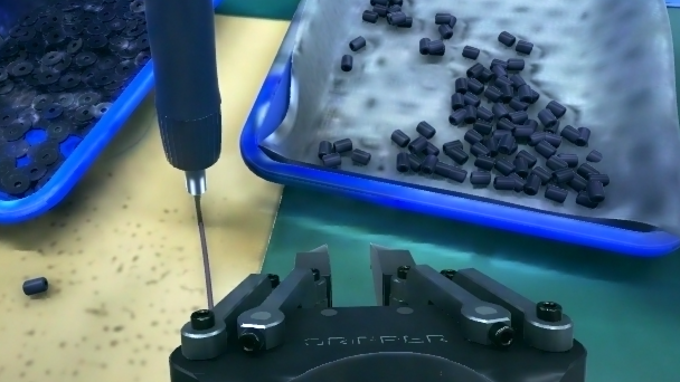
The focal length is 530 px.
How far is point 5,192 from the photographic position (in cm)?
31.3

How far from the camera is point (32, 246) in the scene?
0.30 m

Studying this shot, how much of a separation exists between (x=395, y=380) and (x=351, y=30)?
35.5cm

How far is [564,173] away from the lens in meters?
0.31

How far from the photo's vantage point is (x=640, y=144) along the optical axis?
31.0 cm

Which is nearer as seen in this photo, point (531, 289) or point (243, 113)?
point (531, 289)

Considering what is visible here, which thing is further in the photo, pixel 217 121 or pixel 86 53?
pixel 86 53

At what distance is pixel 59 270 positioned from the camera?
0.956 ft

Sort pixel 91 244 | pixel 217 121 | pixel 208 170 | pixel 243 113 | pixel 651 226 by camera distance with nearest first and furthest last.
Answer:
pixel 217 121 < pixel 651 226 < pixel 91 244 < pixel 208 170 < pixel 243 113

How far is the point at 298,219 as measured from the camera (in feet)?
1.03

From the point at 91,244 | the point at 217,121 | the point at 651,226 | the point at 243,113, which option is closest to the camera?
the point at 217,121

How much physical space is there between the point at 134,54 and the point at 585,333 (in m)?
0.34

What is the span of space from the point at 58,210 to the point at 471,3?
337 millimetres

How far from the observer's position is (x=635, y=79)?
33.8 centimetres

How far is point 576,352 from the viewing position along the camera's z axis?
0.388 ft

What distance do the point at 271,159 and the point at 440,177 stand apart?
103 mm

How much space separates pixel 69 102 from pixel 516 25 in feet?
1.09

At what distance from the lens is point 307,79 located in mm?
354

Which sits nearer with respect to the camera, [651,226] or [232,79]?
[651,226]

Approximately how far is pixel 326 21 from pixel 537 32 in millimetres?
159

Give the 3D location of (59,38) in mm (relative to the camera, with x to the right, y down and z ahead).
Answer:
(-205, -112, 374)

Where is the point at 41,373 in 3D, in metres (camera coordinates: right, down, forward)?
(-0.150, 0.092, 0.260)

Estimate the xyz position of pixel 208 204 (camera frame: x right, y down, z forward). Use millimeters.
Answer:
(-80, 8, 317)
